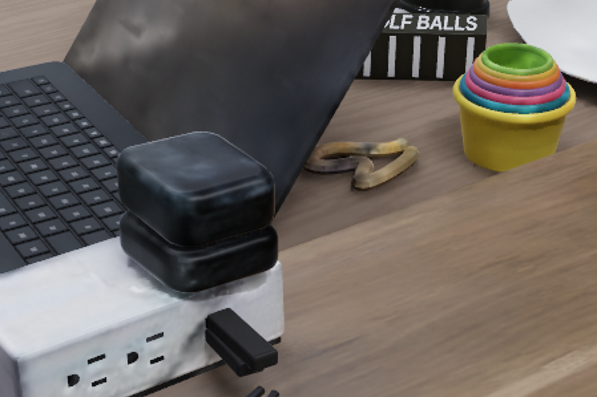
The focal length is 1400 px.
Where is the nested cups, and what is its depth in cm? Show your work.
Location: (528, 120)
Endpoints: (460, 115), (575, 93)
Size in the image = sqrt((575 - 460)**2 + (115 - 93)**2) = 117 px
Actual size ~ 8.3 cm
Distance = focal length * actual size / size in the image = 1400 * 8.3 / 117 = 99.3 cm
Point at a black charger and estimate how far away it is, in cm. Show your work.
Location: (201, 207)
Endpoints: (125, 205), (269, 172)
Size in the image = sqrt((269 - 125)**2 + (205 - 172)**2) = 148 px
Actual size ~ 7.2 cm
Distance = focal length * actual size / size in the image = 1400 * 7.2 / 148 = 68.1 cm
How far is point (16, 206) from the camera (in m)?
0.900
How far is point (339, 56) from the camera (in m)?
0.874
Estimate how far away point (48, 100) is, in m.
1.036
